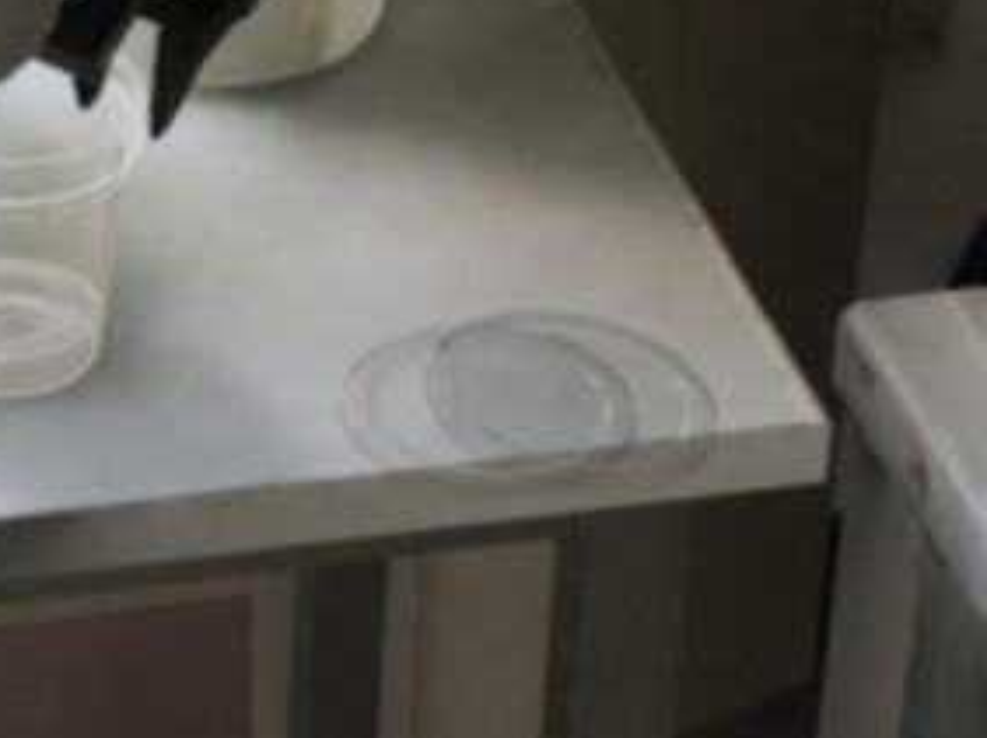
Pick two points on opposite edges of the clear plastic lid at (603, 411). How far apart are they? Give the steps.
Real size ≈ 12.5 cm
Endpoints: (427, 367), (716, 440)
Apparent size = √((716 − 427)² + (440 − 367)²) = 298 px
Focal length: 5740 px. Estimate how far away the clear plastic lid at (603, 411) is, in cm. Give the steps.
Depth = focal length × real size ÷ apparent size = 5740 × 12.5 ÷ 298 = 240.8 cm
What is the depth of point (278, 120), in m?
2.620
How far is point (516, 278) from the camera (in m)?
2.513
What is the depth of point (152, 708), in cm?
318.9
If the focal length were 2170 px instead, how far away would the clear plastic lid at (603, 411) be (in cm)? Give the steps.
Depth = focal length × real size ÷ apparent size = 2170 × 12.5 ÷ 298 = 91.0 cm
